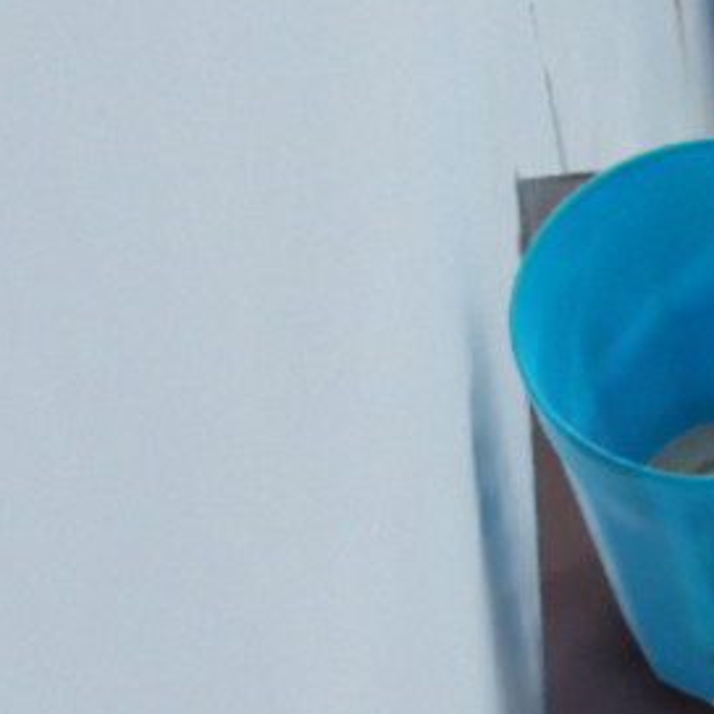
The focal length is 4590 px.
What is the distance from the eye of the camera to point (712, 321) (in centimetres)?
84.3

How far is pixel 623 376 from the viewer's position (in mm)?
842

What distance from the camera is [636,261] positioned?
827 millimetres

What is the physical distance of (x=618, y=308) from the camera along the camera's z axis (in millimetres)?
830

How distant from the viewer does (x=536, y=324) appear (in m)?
0.808

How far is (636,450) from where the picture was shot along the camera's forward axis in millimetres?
858

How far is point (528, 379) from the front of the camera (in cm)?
78.6

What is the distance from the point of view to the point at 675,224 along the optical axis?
32.45 inches

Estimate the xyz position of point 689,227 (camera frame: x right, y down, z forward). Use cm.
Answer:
(6.0, -2.3, 82.5)

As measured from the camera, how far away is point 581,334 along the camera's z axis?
32.55 inches
